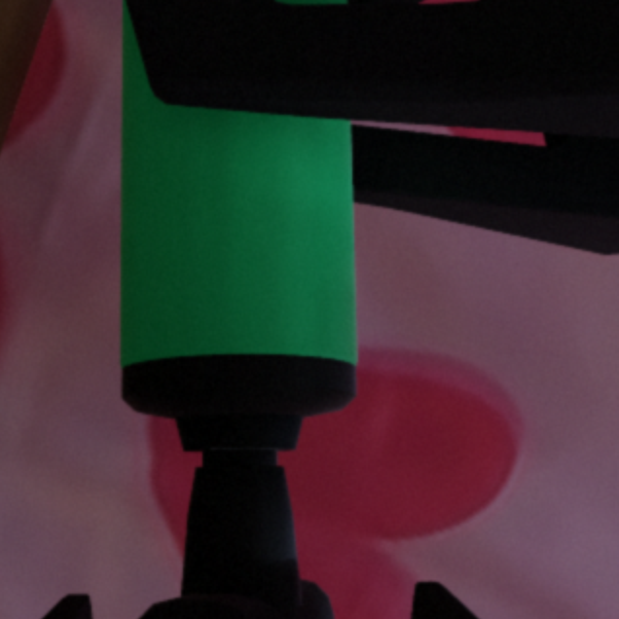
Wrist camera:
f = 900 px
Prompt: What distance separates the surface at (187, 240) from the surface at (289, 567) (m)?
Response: 0.04 metres

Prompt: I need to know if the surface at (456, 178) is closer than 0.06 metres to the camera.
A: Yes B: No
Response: B

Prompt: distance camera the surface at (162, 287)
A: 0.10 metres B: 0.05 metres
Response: A

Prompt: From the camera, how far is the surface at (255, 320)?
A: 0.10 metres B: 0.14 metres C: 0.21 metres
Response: A

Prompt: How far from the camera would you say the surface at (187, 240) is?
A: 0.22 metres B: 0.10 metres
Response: B

